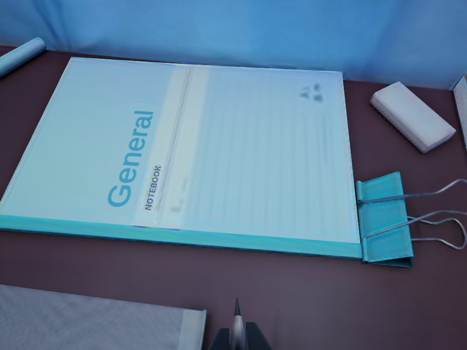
What's the depth of the teal binder clip @ (384, 205) in this frame? Tell me briefly.
Answer:
The depth of the teal binder clip @ (384, 205) is 19 centimetres.
What's the depth of the paper notebook @ (84, 146) in this frame? Tell me briefly.
Answer:
The depth of the paper notebook @ (84, 146) is 22 centimetres.
What's the depth of the white eraser @ (422, 136) in this frame? Tell me briefly.
Answer:
The depth of the white eraser @ (422, 136) is 22 centimetres.
What's the depth of the pen @ (39, 45) in this frame? Tell me briefly.
Answer:
The depth of the pen @ (39, 45) is 27 centimetres.
How much do the fingers need to go left or right to get in line with the paper notebook @ (84, 146)? Answer in a sentence.
Answer:
The left/right gap between the gripper fingers and the paper notebook @ (84, 146) measures 10 centimetres left.
I need to line up with the pen @ (39, 45). How far sideways? Answer in a sentence.
Answer:
With respect to the gripper tips, the lateral displacement of the pen @ (39, 45) is 15 centimetres left.
